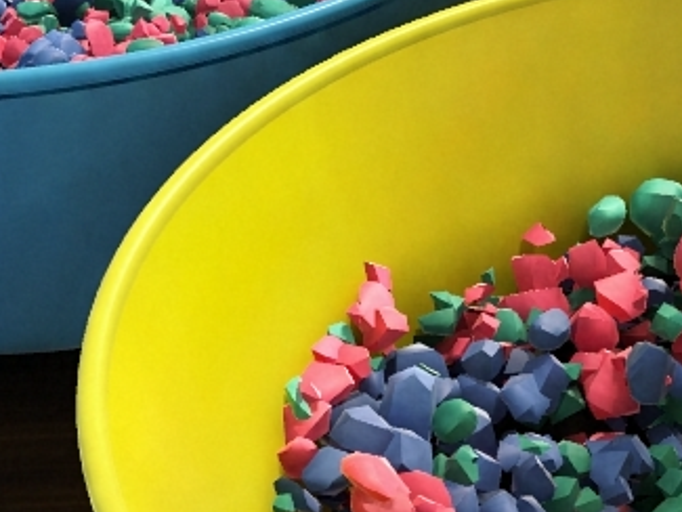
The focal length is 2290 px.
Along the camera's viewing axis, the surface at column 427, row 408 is 277 mm out.
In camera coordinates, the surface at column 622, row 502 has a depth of 279 mm.
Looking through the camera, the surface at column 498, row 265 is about 304 mm away.
